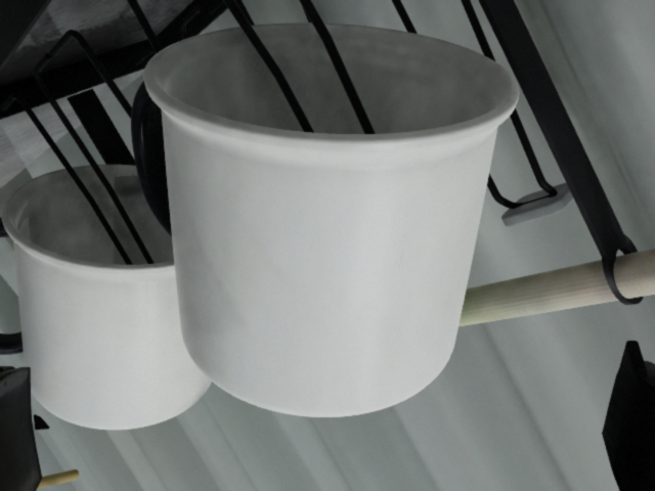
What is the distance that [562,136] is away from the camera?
20.3 cm

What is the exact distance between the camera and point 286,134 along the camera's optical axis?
5.55 inches

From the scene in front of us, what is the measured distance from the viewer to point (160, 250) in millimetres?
351

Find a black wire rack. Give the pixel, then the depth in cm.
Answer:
(508, 301), 23.3 cm

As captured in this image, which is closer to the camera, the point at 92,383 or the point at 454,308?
the point at 454,308

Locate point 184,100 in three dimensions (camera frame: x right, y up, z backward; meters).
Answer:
(-0.040, 0.041, -0.197)

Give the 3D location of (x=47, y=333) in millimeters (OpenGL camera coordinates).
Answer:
(-112, -35, -278)

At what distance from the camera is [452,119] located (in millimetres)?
209

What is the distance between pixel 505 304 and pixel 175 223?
115mm

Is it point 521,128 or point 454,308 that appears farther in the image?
point 521,128

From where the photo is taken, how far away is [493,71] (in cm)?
18.8

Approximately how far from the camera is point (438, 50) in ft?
0.681

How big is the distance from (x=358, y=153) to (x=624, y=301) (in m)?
0.110

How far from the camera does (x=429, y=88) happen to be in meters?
0.213

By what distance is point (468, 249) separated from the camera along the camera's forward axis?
183mm

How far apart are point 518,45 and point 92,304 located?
0.581 feet

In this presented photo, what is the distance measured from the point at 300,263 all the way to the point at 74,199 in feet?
0.659

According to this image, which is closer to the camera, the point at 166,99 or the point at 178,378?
the point at 166,99
